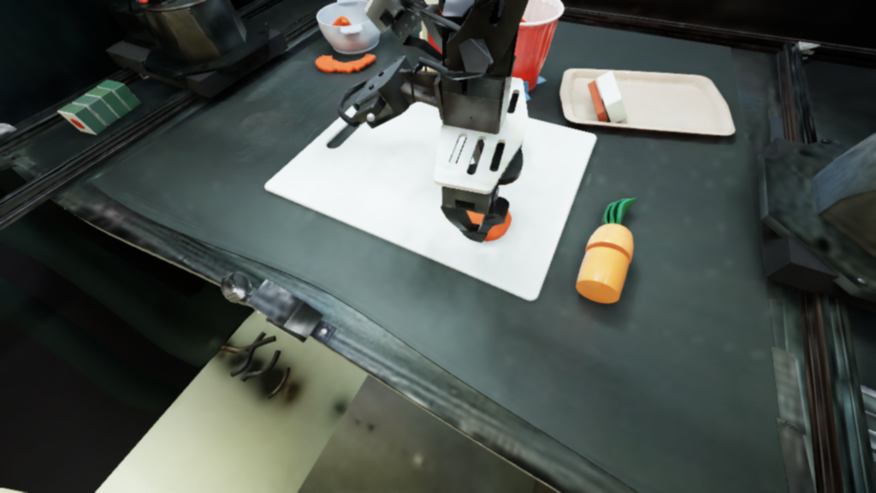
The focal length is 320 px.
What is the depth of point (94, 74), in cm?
56.4
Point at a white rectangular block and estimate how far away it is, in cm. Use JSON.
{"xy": [609, 103], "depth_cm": 42.6}
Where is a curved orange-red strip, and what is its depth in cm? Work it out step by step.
Location: (322, 64)
Edges: (315, 64), (369, 63)
Size in pixels = sqrt((369 - 315)^2 + (64 - 63)^2) = 54 px
True size ≈ 9.9 cm
Depth = focal length * true size / size in pixels = 320 * 9.9 / 54 = 58.7 cm
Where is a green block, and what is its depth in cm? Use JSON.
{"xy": [92, 103], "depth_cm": 48.8}
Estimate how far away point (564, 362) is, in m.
0.278
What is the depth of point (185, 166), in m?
0.449
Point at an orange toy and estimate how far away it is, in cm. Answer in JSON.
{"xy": [618, 239], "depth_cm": 29.8}
